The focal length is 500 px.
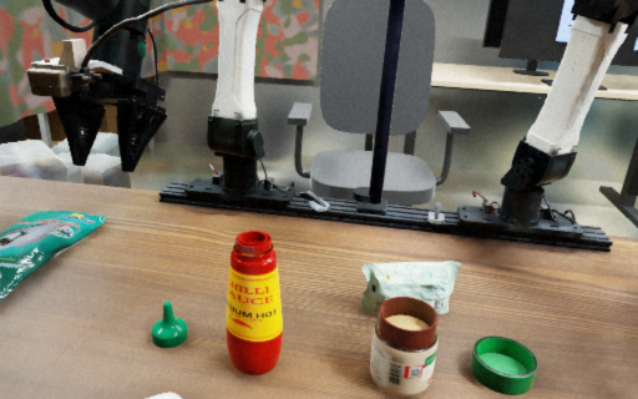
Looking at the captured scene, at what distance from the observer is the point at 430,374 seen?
51.1 cm

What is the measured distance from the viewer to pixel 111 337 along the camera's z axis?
57.6 centimetres

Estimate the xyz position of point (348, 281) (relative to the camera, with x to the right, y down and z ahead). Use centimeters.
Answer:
(4.2, 11.7, 71.0)

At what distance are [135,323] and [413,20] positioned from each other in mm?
1753

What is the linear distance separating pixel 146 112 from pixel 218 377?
0.987 feet

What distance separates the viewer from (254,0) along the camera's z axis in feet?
2.60

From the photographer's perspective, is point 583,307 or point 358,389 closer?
point 358,389

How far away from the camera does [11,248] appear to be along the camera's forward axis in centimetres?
70.5

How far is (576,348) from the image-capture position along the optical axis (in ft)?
1.96

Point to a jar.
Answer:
[408, 358]

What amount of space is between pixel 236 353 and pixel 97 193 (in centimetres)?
58.1

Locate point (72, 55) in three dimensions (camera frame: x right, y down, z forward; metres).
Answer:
(-0.237, -0.139, 0.478)

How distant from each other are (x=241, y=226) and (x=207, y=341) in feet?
0.99

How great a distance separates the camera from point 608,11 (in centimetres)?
64.3

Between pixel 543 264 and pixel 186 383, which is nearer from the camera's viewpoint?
pixel 186 383

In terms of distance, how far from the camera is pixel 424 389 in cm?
51.3

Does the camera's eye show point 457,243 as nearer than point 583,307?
No

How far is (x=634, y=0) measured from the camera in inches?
25.51
